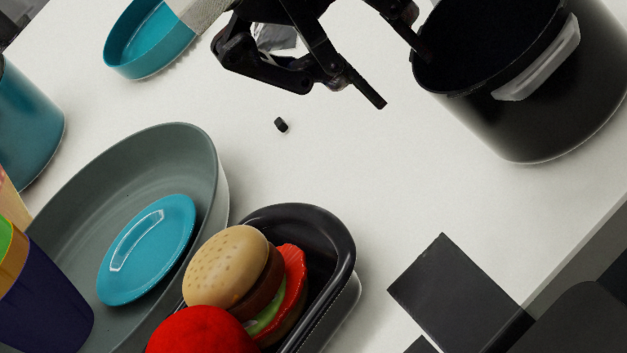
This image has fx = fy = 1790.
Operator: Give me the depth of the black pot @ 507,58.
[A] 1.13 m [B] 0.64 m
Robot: A
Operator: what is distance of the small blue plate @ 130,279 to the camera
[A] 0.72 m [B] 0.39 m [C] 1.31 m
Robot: C
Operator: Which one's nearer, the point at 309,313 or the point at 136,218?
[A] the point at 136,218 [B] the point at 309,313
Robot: B
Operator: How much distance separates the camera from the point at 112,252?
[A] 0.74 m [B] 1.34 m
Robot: B
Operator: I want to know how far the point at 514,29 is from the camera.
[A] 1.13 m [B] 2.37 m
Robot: A
